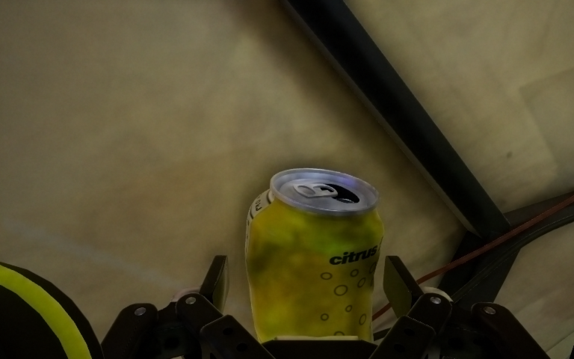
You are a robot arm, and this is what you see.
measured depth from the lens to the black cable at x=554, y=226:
231 mm
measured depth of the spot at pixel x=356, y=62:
157 mm
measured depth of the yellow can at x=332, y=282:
147 mm
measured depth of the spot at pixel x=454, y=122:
213 mm
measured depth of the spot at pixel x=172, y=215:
168 mm
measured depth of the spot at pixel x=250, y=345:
99 mm
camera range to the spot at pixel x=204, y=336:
106 mm
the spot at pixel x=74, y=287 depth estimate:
164 mm
